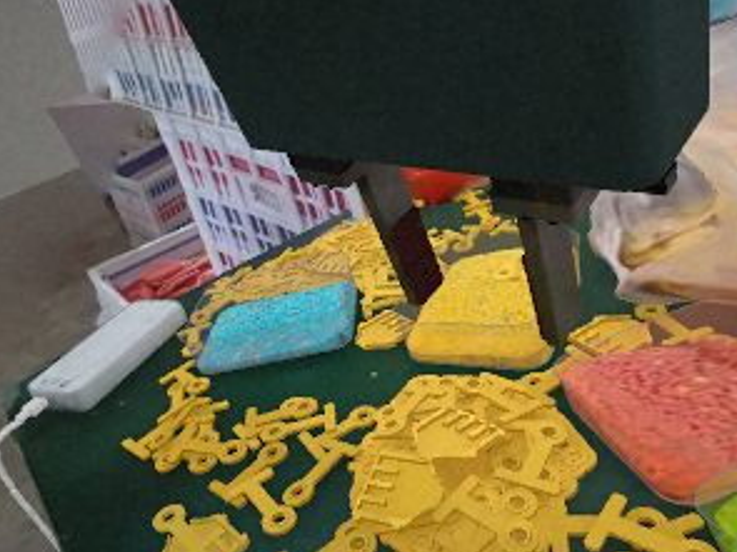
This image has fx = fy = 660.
Pixel 218,440 closer than 0.8 m to the lens?
Answer:
Yes
Which of the two, pixel 545,500 or pixel 483,276, is further from the camera?
Answer:
Of pixel 545,500 and pixel 483,276, the one farther from the camera is pixel 483,276.
Out of pixel 643,108 and pixel 723,3, which is closer in?
Answer:
Between pixel 643,108 and pixel 723,3, the one closer to the camera is pixel 643,108.
